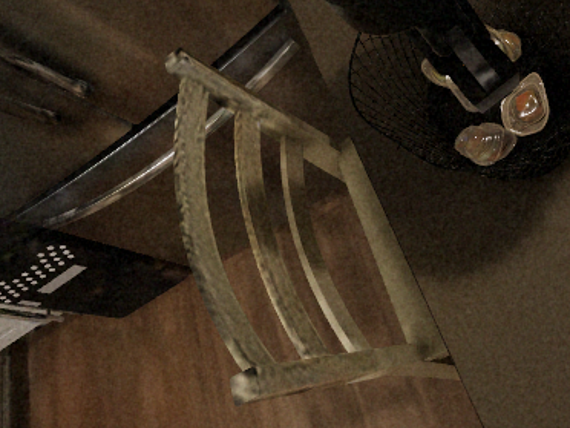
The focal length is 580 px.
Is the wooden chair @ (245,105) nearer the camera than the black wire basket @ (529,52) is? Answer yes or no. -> no
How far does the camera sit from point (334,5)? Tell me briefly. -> It's 0.27 metres away.
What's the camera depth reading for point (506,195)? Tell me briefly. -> Its depth is about 0.49 metres.
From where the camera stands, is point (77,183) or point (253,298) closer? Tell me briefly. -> Going with point (77,183).
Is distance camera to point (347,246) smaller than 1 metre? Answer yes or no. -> no
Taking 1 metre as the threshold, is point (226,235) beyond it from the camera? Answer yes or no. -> yes
